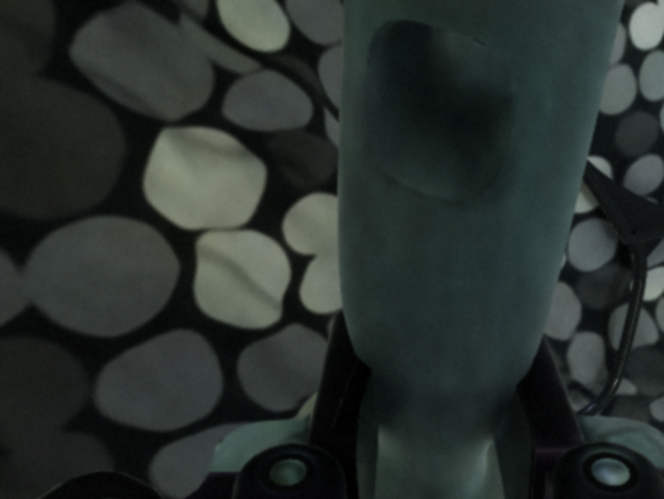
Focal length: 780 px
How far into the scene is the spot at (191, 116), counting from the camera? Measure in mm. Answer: Roughly 275mm.
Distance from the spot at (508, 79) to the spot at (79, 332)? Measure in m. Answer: Roughly 0.216m.
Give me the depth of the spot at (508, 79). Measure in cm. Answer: Roughly 7.6cm.
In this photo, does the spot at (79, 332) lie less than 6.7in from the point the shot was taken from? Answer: No.
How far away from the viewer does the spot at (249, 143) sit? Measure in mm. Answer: Roughly 287mm.
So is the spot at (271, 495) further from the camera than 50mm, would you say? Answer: Yes.
